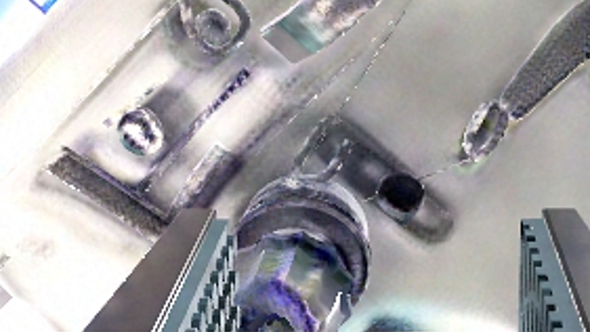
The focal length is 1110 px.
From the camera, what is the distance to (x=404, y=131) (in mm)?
205

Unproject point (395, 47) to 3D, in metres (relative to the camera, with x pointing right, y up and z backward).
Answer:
(0.018, 0.022, -0.201)

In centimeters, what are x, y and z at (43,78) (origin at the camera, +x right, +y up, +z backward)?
(-4.9, 1.7, -22.1)

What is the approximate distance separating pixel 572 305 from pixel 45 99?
13.0cm

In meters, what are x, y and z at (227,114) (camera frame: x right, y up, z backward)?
(-0.012, 0.010, -0.209)

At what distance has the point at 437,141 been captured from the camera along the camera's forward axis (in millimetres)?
204

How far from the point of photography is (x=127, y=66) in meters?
0.21

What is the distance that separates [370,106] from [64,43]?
0.06m

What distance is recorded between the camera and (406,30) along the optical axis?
20.0 centimetres

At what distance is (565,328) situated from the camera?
11.6 centimetres

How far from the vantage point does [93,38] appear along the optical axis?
0.708 ft

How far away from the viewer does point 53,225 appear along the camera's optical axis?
8.66 inches

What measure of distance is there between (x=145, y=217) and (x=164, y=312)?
0.302ft

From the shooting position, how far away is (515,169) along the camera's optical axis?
202mm

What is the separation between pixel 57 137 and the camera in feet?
0.72
